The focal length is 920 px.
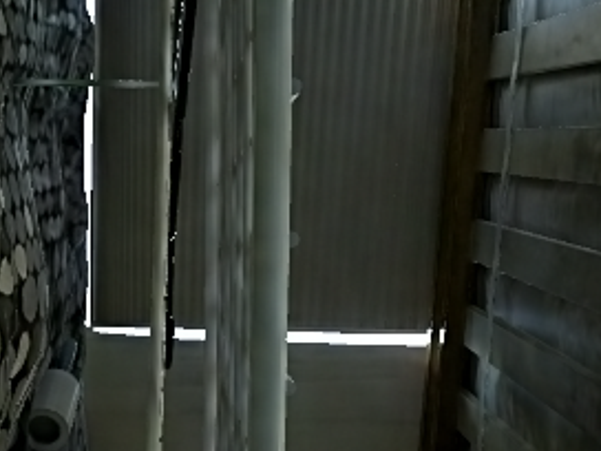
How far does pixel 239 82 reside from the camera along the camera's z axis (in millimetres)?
276

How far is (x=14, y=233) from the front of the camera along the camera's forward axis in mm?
791

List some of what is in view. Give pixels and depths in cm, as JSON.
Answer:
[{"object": "white cylinder", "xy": [49, 410], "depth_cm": 106.9}, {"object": "white wire rack", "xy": [160, 226], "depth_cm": 50.5}]

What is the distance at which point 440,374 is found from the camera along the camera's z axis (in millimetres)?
1652

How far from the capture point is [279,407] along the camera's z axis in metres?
0.163

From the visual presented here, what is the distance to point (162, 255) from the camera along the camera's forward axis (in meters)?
0.496

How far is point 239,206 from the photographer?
0.275 metres

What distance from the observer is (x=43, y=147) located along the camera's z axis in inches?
43.05

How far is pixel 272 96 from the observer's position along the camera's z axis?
0.538 ft
